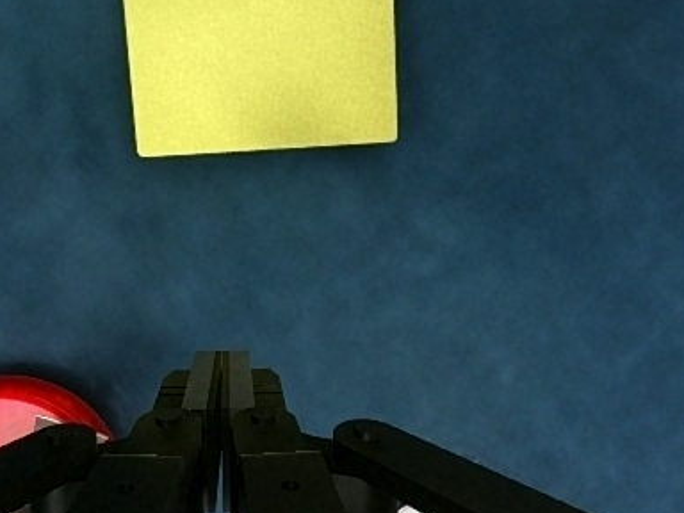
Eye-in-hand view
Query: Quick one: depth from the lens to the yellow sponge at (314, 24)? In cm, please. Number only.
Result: 21.9
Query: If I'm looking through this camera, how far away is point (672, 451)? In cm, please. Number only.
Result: 30.6
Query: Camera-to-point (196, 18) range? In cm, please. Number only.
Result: 21.2
